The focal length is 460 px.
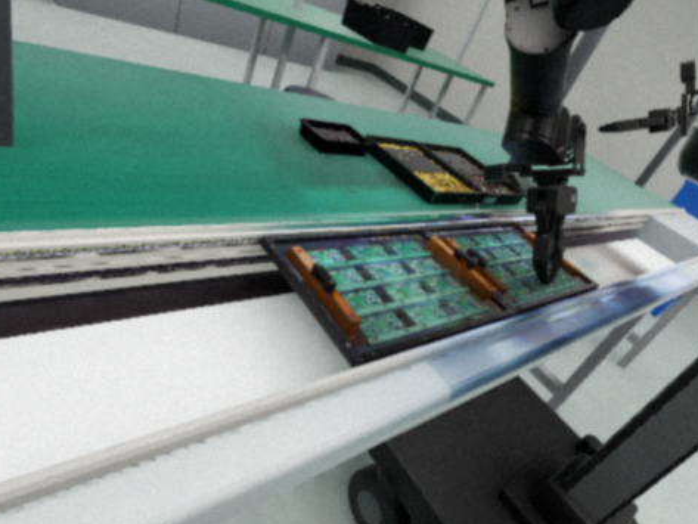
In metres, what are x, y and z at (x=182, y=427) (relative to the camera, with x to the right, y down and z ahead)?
(-0.127, 0.127, 0.355)

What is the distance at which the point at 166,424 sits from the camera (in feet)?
1.547

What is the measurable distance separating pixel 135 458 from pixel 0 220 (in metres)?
0.300

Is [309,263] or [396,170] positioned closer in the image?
[309,263]

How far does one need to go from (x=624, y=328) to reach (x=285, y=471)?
4.561 ft

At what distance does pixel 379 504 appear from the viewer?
3.430 feet

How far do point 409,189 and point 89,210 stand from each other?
1.992 feet

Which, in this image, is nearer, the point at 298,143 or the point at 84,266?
the point at 84,266

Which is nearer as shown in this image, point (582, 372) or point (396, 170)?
point (396, 170)

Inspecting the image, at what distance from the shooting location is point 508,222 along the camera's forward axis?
992 mm

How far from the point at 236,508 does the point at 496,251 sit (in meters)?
0.664

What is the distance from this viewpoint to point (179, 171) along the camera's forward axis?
2.194 feet

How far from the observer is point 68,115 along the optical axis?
2.244 ft

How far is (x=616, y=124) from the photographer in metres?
1.103

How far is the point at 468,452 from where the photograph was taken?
41.81 inches

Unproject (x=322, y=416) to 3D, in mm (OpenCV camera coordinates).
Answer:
(-24, 141, 418)

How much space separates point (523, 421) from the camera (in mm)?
1216
